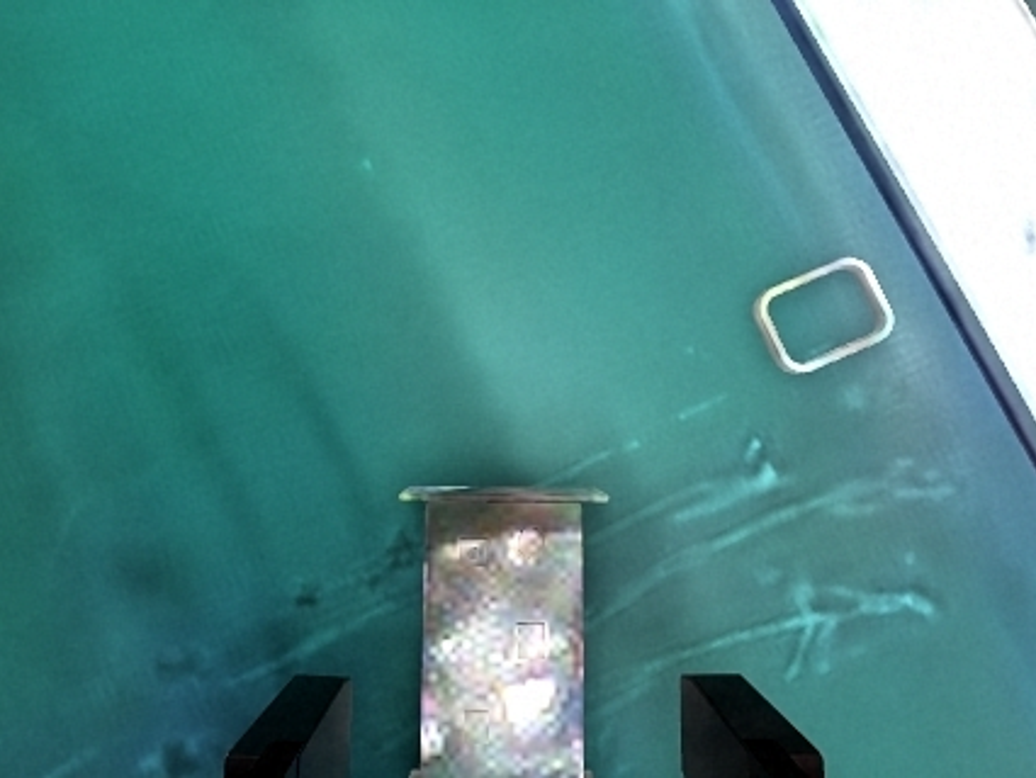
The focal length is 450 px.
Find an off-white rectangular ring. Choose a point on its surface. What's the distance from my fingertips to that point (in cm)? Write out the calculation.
Where the fingertips would meet: at (516, 727), depth ≈ 6.8 cm
Off-white rectangular ring: at (767, 324), depth ≈ 10.7 cm
Ahead = object depth - fingertip depth = 10.7 - 6.8 = 3.9 cm
Right of the fingertips ≈ 6.2 cm
Down from the fingertips ≈ -6.7 cm
Distance = √(ahead² + right² + down²) = √(3.9² + 6.2² + (-6.7)²) = 9.9 cm
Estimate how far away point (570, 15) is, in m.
0.116
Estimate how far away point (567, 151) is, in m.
0.114
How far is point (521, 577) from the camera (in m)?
0.097
